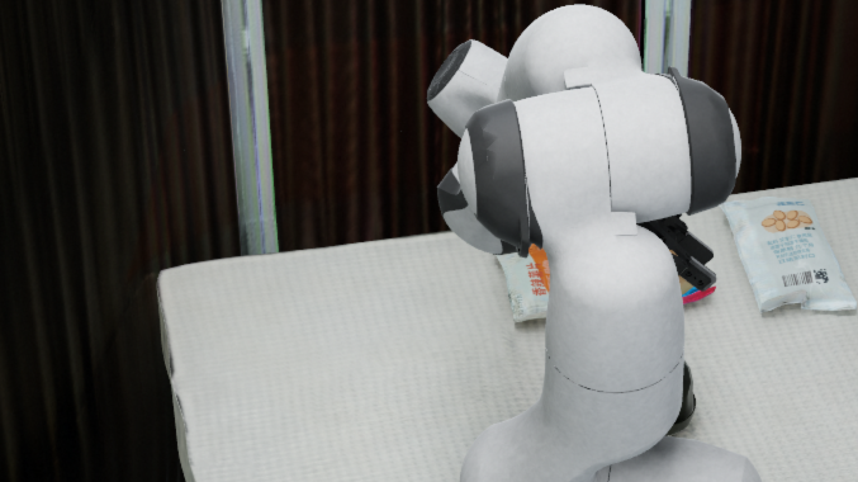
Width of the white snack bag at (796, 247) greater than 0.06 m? Yep.
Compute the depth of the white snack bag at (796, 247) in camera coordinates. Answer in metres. 3.19 m.
